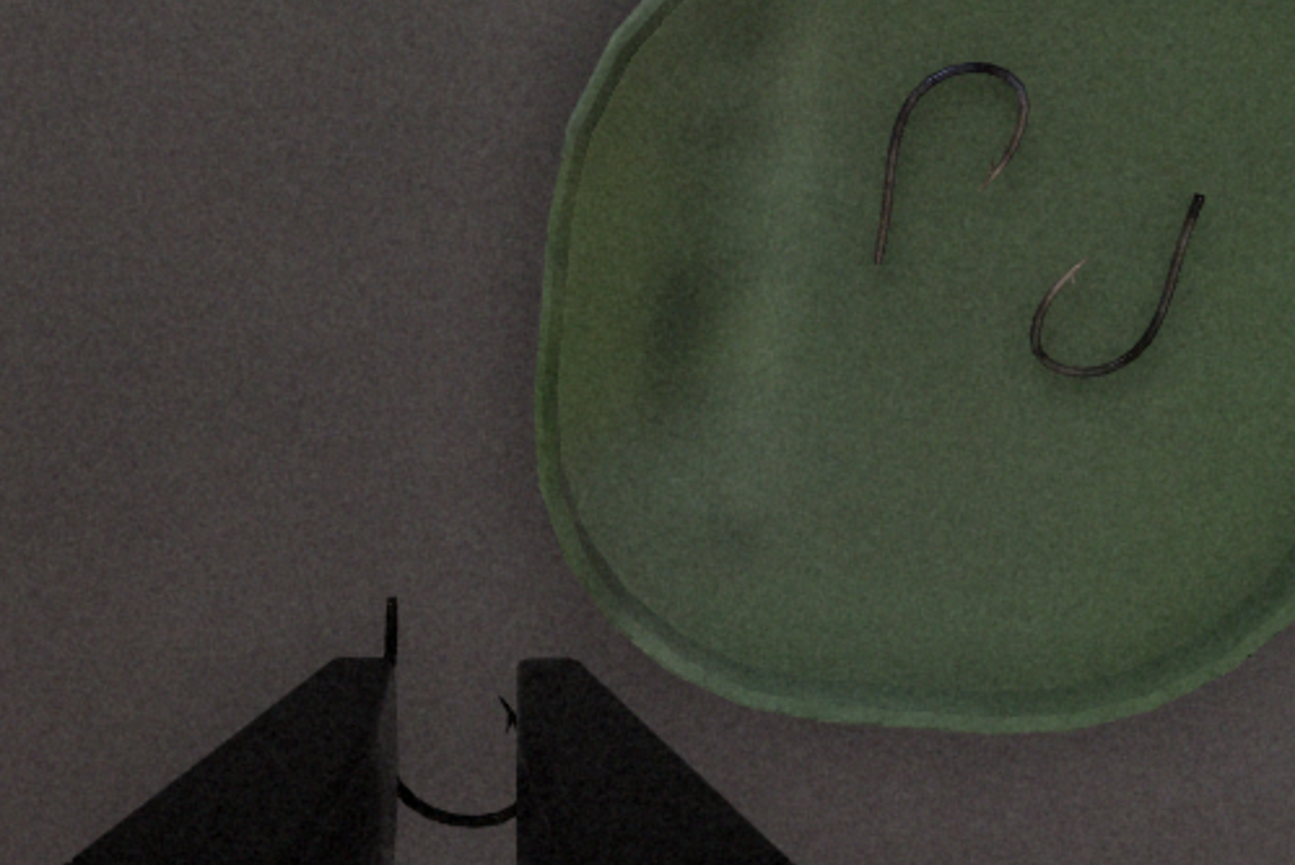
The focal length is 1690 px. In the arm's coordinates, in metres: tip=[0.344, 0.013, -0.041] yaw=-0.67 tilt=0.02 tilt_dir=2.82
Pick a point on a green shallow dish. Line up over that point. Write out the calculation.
Green shallow dish: at (1008, 580)
Going straight down, the gripper lands at: (465, 551)
Gap right in the picture ≈ 0.045 m
Gap up in the picture ≈ 0.000 m
Picture right, in the arm's axes = (cos(yaw), sin(yaw)) = (cos(-0.67), sin(-0.67)) = (0.784, -0.621)
Picture up, in the arm's axes = (-sin(yaw), cos(yaw)) = (0.621, 0.784)
Move = gap right × picture right + gap up × picture up = 0.045 × (0.784, -0.621) + 0.000 × (0.621, 0.784) = (0.035, -0.028) m
Target = tip + move = (0.344, 0.013) + (0.035, -0.028) = (0.379, -0.015) m
Length of the move = √(0.035² + (-0.028)²) = 0.045 m
Already lined up (within 0.02 m)? 0.045 ≥ 0.02, so no
